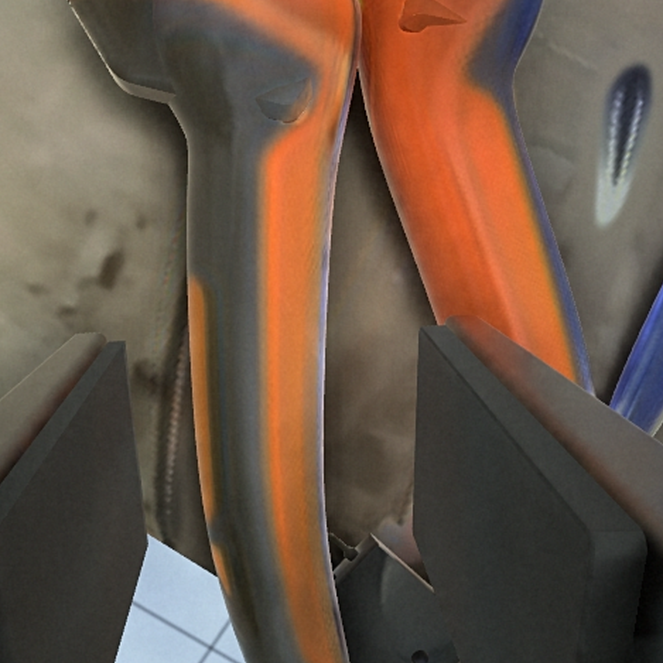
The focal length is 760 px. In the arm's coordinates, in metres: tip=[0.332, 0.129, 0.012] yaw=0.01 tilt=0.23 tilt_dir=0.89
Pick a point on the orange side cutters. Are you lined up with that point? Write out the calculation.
Orange side cutters: pixel (424, 102)
Where the gripper would land: (268, 429)
Error right in the picture ≈ 0.022 m
Error up in the picture ≈ 0.041 m
Picture right, in the arm's axes = (cos(yaw), sin(yaw)) = (cos(0.01), sin(0.01)) = (1.000, 0.010)
Picture up, in the arm's axes = (-sin(yaw), cos(yaw)) = (-0.010, 1.000)
Move = error right × picture right + error up × picture up = 0.022 × (1.000, 0.010) + 0.041 × (-0.010, 1.000) = (0.022, 0.041) m
New position = tip + move = (0.332, 0.129) + (0.022, 0.041) = (0.354, 0.170) m
Length of the move = √(0.022² + 0.041²) = 0.047 m
Lined up (within 0.02 m)? 0.047 ≥ 0.02, so no
